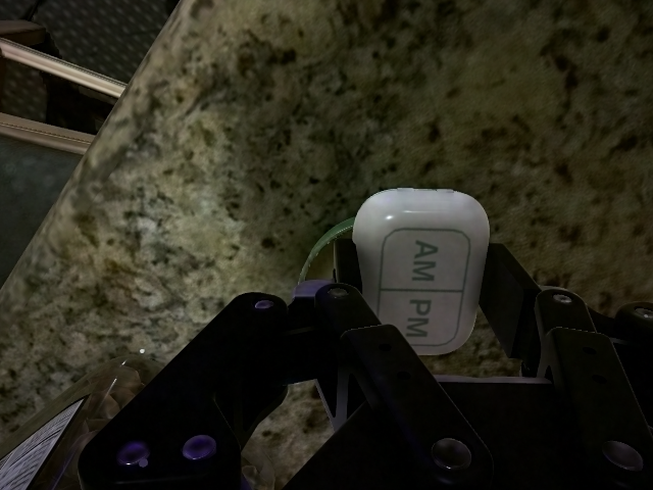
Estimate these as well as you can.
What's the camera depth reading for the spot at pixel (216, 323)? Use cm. Roughly 10.9 centimeters
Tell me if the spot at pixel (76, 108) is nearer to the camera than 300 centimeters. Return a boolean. True
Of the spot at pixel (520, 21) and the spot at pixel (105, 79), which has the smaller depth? The spot at pixel (520, 21)
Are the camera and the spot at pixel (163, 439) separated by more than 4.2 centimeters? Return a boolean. True
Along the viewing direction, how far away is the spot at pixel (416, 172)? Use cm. Roughly 21.4 centimeters
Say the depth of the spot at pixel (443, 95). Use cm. Roughly 20.2 centimeters
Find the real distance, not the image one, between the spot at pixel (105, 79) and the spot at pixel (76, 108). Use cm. Roughly 31.2 centimeters
